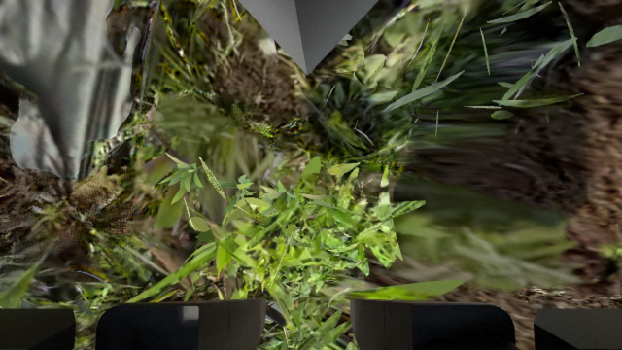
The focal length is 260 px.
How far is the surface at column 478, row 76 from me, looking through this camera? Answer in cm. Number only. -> 17.7
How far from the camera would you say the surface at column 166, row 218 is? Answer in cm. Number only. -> 23.3
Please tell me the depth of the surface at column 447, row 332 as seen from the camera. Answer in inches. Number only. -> 2.9
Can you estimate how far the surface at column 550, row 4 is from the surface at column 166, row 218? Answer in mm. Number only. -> 313
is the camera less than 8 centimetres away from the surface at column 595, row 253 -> nope
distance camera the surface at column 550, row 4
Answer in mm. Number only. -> 152
